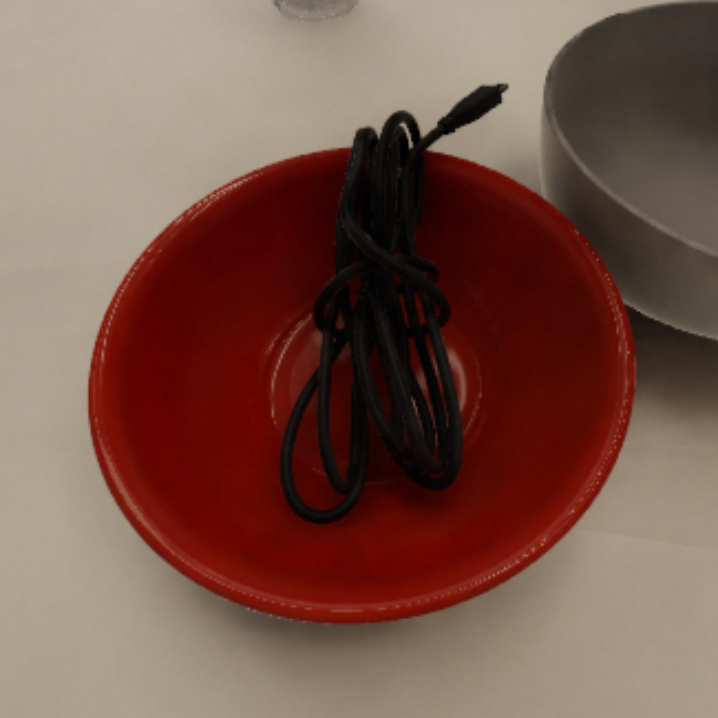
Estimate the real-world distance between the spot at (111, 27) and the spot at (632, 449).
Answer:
Around 45.7 centimeters
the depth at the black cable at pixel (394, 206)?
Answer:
Around 13.6 centimeters
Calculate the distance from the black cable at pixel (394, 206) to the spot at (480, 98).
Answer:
Around 6.3 centimeters
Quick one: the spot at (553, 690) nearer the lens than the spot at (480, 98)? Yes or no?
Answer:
Yes
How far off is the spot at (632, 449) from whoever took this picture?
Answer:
Around 15.3 centimeters
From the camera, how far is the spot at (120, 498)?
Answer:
Around 11.5 centimeters
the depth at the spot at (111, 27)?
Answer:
Around 34.6 centimeters
